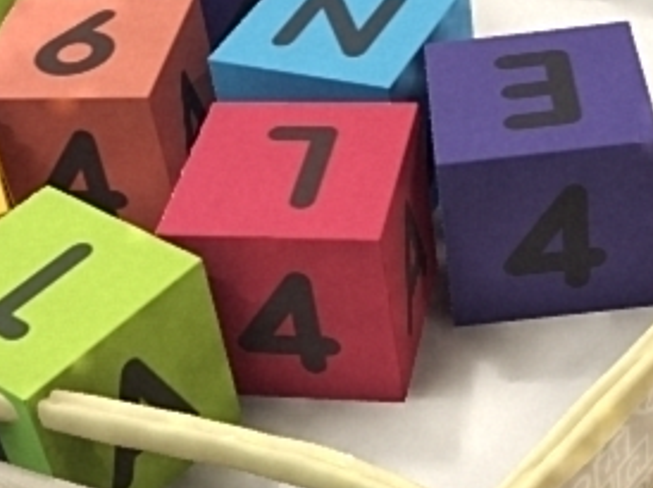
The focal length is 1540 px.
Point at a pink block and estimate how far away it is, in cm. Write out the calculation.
Pixel: (315, 208)
Edges: (296, 102), (296, 397)
Size in pixels = 397 − 102 = 295 px
Physical size ≈ 6.8 cm
Distance = focal length × physical size / size in pixels = 1540 × 6.8 / 295 = 35.5 cm
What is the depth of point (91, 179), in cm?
38.8
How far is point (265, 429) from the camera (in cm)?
34.9
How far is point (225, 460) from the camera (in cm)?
28.7
